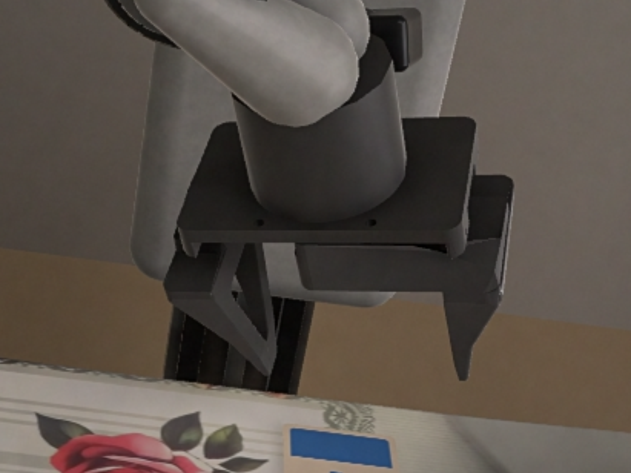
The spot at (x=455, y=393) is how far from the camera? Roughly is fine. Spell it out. two hundred eighteen centimetres
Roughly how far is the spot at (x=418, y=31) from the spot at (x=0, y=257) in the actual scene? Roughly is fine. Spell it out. one hundred eighty-five centimetres
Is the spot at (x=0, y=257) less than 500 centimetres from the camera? yes
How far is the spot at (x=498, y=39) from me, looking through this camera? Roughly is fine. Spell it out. two hundred nineteen centimetres
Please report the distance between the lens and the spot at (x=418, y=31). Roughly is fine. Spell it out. fifty-five centimetres
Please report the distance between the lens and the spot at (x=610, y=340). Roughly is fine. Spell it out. two hundred forty-two centimetres
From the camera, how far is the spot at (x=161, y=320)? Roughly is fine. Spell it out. two hundred twenty-two centimetres
